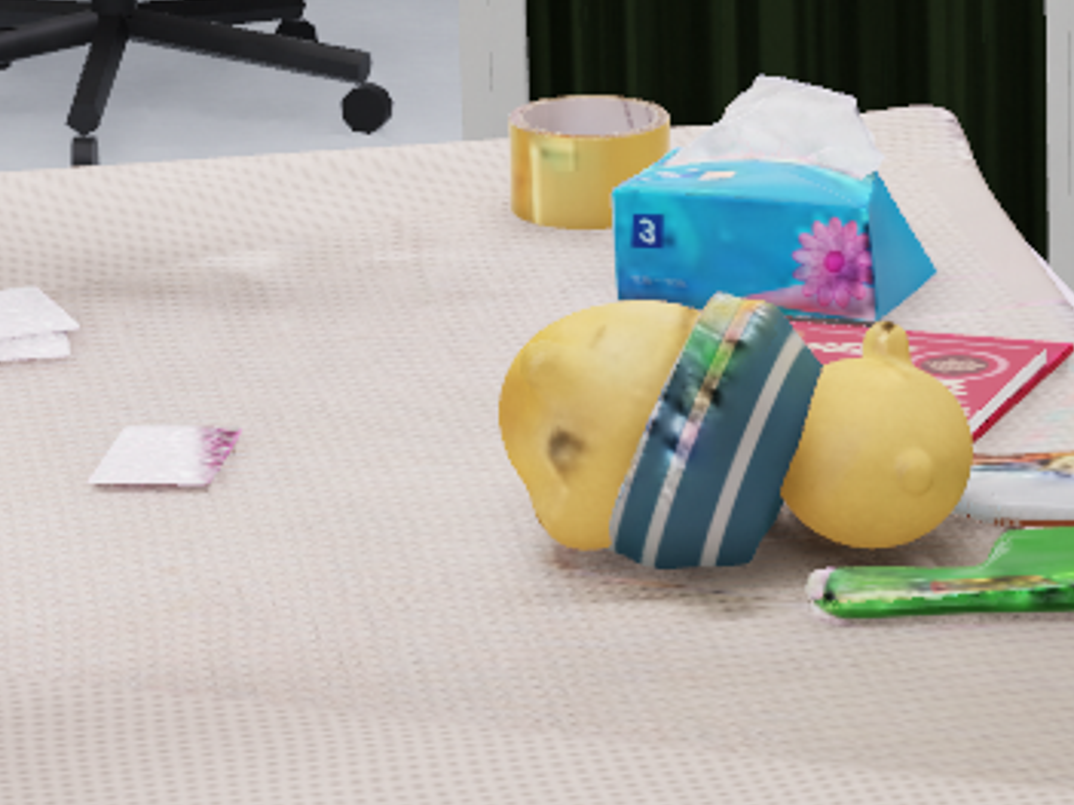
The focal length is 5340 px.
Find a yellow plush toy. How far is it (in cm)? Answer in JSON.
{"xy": [763, 430], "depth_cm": 227.5}
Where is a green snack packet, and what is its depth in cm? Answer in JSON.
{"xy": [1014, 586], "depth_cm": 223.3}
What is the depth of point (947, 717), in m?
2.116
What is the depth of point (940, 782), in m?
2.048
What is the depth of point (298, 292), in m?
2.745
